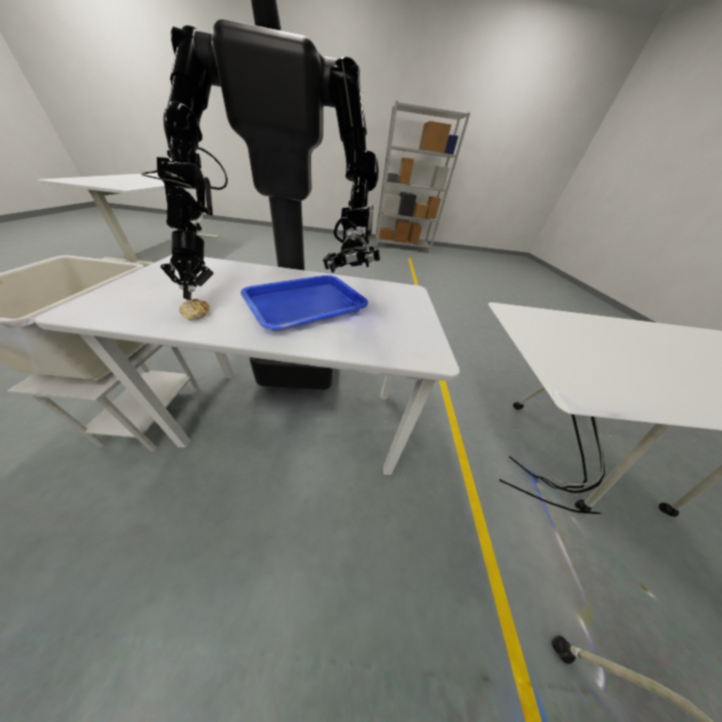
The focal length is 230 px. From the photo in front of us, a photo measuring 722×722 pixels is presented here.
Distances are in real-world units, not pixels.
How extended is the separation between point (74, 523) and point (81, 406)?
66.9 centimetres

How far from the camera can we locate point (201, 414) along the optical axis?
50.07 inches

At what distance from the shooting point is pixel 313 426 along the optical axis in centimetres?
128.8

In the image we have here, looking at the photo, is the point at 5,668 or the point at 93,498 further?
the point at 93,498

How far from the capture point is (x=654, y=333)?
0.94m

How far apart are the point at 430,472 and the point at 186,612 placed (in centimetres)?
104.9

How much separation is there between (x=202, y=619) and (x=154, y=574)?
238 mm

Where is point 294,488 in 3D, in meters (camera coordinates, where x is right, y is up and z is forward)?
(-0.306, -0.588, 1.041)

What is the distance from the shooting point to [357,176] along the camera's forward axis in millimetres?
763

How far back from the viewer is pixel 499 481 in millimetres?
1163

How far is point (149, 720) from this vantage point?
0.59 m

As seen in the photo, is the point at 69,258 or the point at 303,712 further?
the point at 69,258

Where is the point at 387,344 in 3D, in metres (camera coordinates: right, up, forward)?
(0.082, 0.050, 0.686)

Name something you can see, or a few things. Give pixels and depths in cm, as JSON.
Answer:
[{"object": "blue tray", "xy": [284, 305], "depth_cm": 79.0}]

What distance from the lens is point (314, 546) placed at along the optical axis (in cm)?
89.4

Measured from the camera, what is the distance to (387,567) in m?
0.87

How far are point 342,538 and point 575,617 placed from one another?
890 mm

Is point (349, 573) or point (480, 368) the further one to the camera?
point (480, 368)
